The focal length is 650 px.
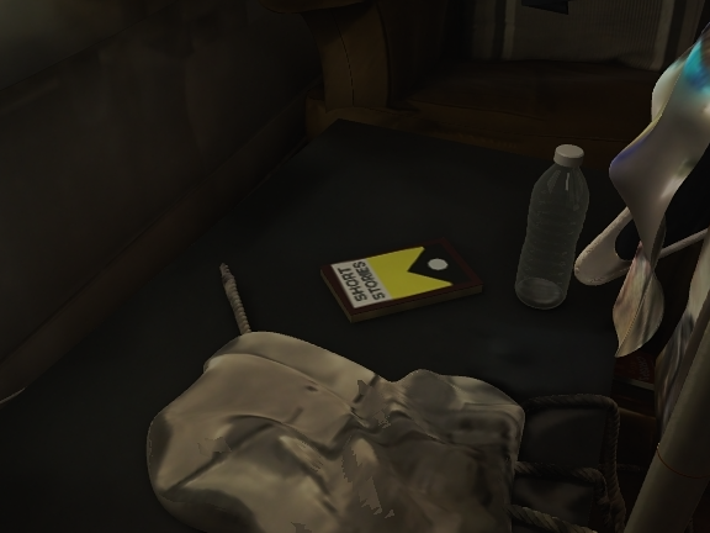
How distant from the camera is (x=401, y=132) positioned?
118.1 centimetres

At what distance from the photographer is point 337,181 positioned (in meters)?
1.03

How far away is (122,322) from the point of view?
29.99 inches

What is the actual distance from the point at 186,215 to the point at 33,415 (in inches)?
38.41

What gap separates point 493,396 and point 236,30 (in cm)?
131.9

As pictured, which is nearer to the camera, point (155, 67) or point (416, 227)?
point (416, 227)

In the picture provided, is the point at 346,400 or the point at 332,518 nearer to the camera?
the point at 332,518

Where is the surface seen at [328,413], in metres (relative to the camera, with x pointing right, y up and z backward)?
(-0.024, -0.137, -0.607)

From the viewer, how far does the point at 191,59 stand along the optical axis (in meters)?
1.50

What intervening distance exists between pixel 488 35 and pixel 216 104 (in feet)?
2.25

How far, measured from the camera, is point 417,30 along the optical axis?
1352mm

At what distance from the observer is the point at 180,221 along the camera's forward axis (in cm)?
156.5

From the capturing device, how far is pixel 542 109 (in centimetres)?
123.6

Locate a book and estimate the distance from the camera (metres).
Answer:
(429, 272), 0.816 metres

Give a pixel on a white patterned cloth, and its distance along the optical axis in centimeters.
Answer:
(666, 157), 32.6 centimeters

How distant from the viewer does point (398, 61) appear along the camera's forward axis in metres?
1.28

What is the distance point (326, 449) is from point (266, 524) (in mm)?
87

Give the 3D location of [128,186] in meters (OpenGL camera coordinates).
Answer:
(-0.466, 0.164, -1.372)

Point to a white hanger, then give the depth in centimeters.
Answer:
[598, 256], 58.5 centimeters

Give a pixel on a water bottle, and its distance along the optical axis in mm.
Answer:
[559, 186], 686 mm

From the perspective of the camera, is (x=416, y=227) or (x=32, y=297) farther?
(x=32, y=297)
